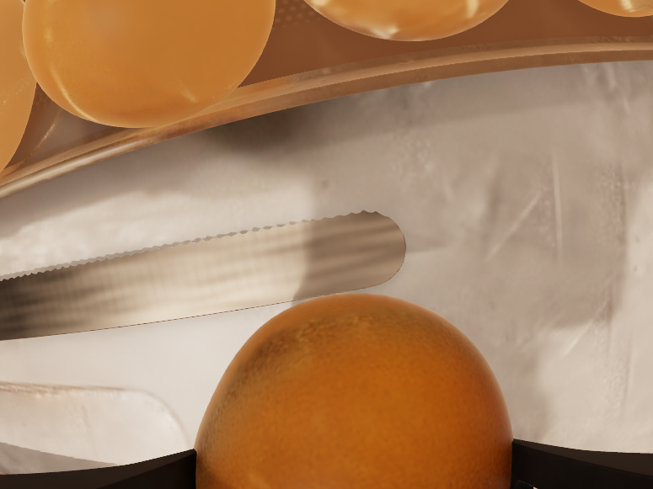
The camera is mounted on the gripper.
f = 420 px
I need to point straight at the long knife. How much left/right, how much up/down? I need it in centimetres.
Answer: Left: 8.5 cm, then up: 3.6 cm
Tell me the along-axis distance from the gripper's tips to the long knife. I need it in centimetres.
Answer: 5.7 cm
